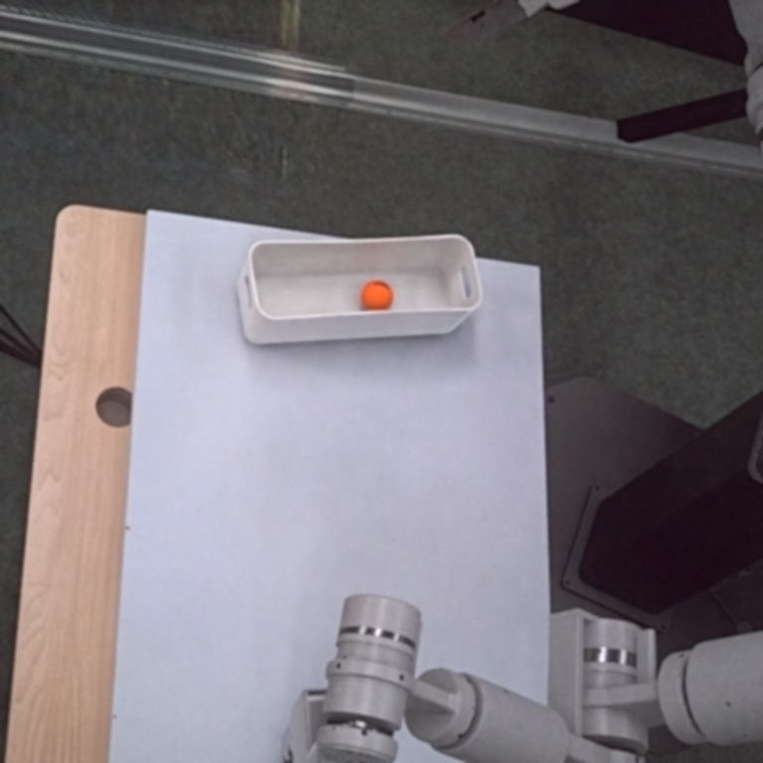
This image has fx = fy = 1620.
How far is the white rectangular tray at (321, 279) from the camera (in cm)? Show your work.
Actual size ≈ 29.1 cm
Opposite edges: (238, 293), (479, 280)
Size in pixels = √((479 - 238)² + (293 - 280)²) = 241 px
Distance from the camera = focal length × actual size / size in pixels = 1620 × 29.1 / 241 = 195.6 cm
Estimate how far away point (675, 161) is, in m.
3.05
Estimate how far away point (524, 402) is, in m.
2.00
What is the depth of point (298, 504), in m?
1.86
